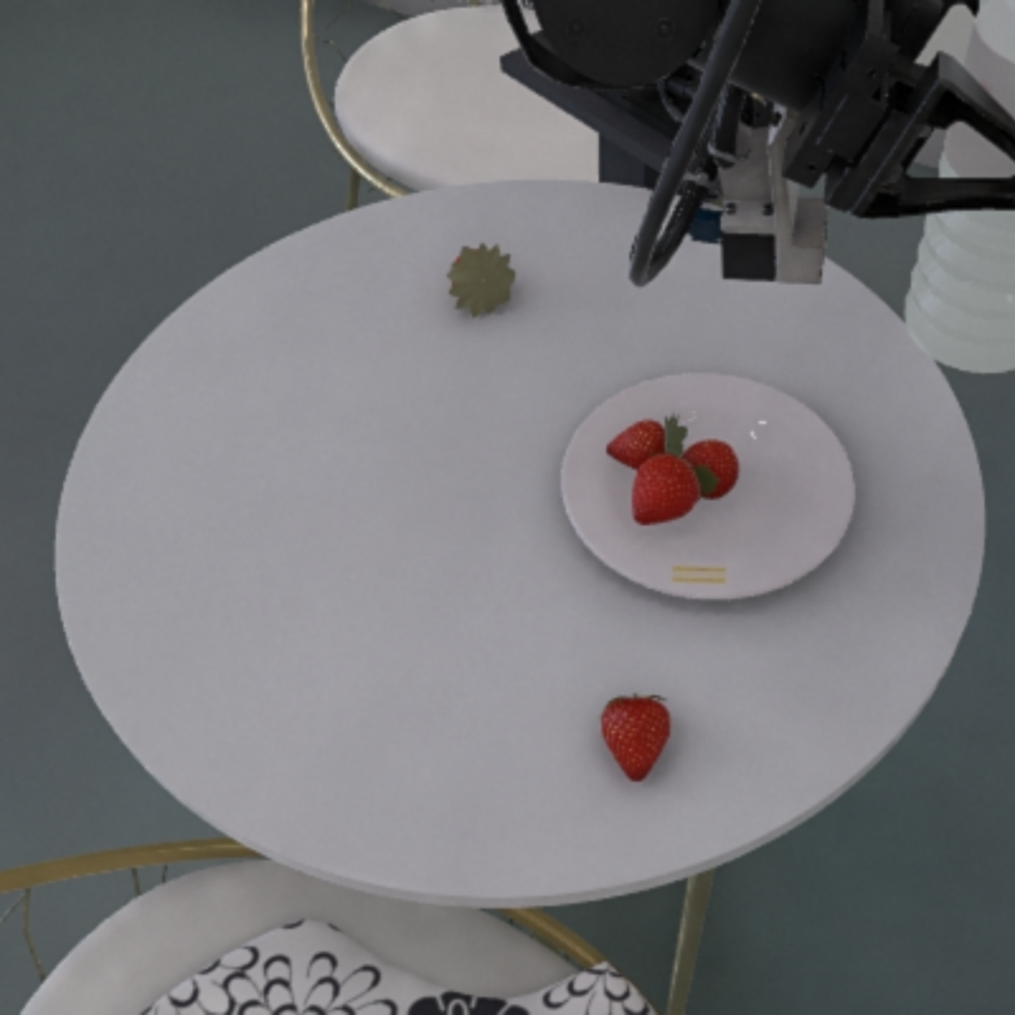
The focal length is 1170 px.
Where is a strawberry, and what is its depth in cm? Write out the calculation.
Location: (653, 498)
Endpoints: (649, 524), (681, 459)
Apparent size = √((681 - 649)² + (524 - 459)²) = 72 px
Actual size ≈ 3.8 cm
Depth = focal length · actual size / apparent size = 1170 · 3.8 / 72 = 61.8 cm
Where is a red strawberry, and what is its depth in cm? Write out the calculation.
Location: (478, 285)
Endpoints: (451, 284), (514, 275)
Apparent size = √((514 - 451)² + (284 - 275)²) = 64 px
Actual size ≈ 4.1 cm
Depth = focal length · actual size / apparent size = 1170 · 4.1 / 64 = 75.0 cm
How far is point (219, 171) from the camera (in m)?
1.962
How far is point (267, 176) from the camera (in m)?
1.954
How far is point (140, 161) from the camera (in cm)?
198.0
